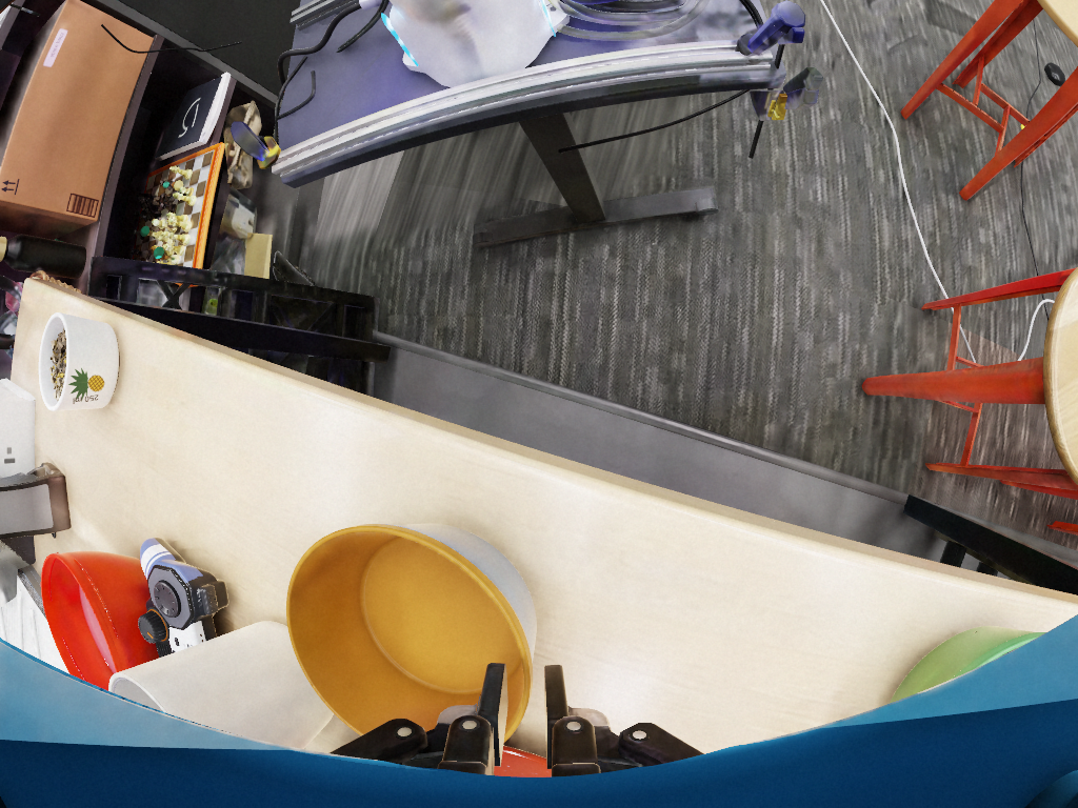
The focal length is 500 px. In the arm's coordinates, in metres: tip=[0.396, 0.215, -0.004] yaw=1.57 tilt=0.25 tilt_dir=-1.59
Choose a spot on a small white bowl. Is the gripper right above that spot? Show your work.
Small white bowl: pixel (97, 383)
Going straight down, the gripper lands at: (562, 616)
Gap right in the picture ≈ -0.376 m
Gap up in the picture ≈ 0.119 m
Picture right, in the arm's axes = (cos(yaw), sin(yaw)) = (cos(1.57), sin(1.57)) = (0.001, 1.000)
Picture up, in the arm's axes = (-sin(yaw), cos(yaw)) = (-1.000, 0.001)
Move = gap right * picture right + gap up * picture up = -0.376 * (0.001, 1.000) + 0.119 * (-1.000, 0.001) = (-0.119, -0.376) m
Goal = tip + move = (0.396, 0.215) + (-0.119, -0.376) = (0.277, -0.161) m
Length of the move = sqrt((-0.119)^2 + (-0.376)^2) = 0.394 m
Lined up (within 0.02 m)? 0.394 >= 0.02, so no
